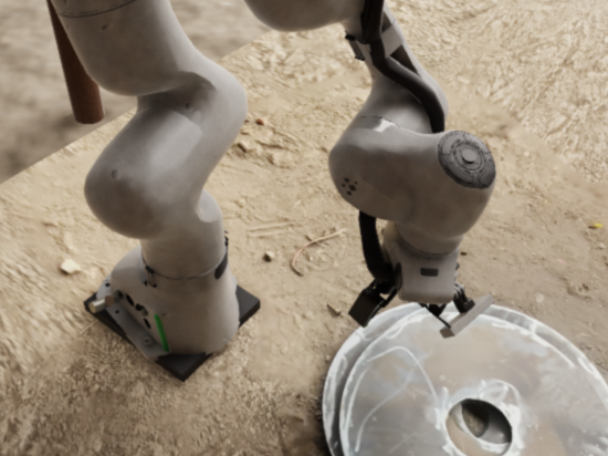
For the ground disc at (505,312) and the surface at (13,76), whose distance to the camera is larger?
the surface at (13,76)

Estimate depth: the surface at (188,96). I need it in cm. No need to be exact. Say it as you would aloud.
eighty-three centimetres

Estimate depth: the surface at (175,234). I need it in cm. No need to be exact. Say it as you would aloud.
eighty-five centimetres

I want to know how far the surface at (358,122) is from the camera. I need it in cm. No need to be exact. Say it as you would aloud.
eighty-two centimetres

